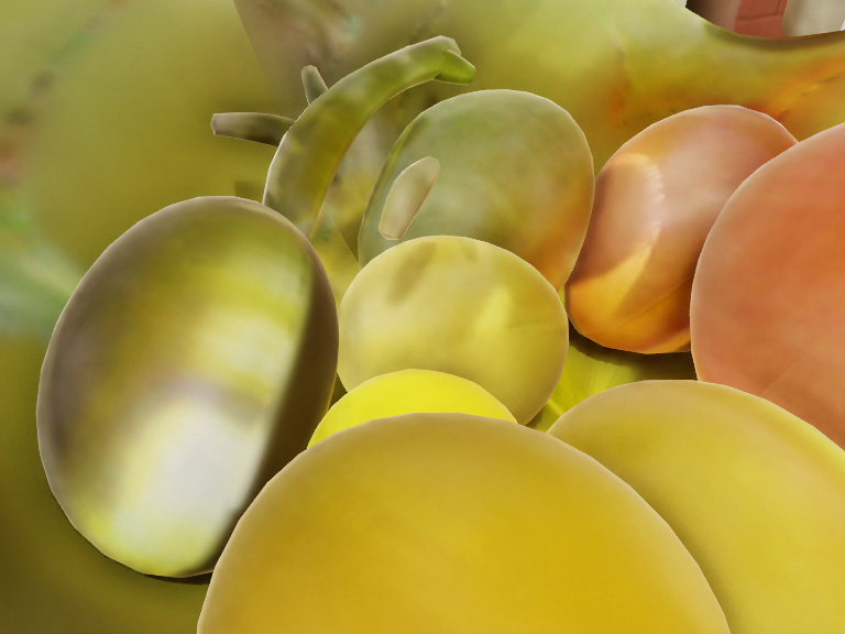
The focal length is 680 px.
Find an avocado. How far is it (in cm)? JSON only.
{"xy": [133, 435], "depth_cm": 11.5}
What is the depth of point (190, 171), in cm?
19.5
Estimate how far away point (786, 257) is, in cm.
12.4
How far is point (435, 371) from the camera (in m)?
0.142
